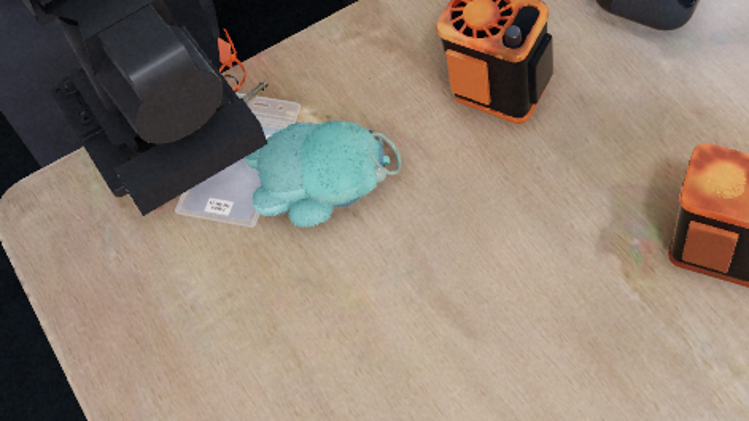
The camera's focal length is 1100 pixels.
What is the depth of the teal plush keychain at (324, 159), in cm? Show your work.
Real size ≈ 11.1 cm
Endpoints: (252, 205), (373, 129)
Apparent size = sqrt((373 - 252)^2 + (205 - 129)^2) = 143 px
Depth = focal length * real size / apparent size = 1100 * 11.1 / 143 = 85.4 cm
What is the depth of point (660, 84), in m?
0.913
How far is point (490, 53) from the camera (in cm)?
82.7
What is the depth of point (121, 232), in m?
0.846
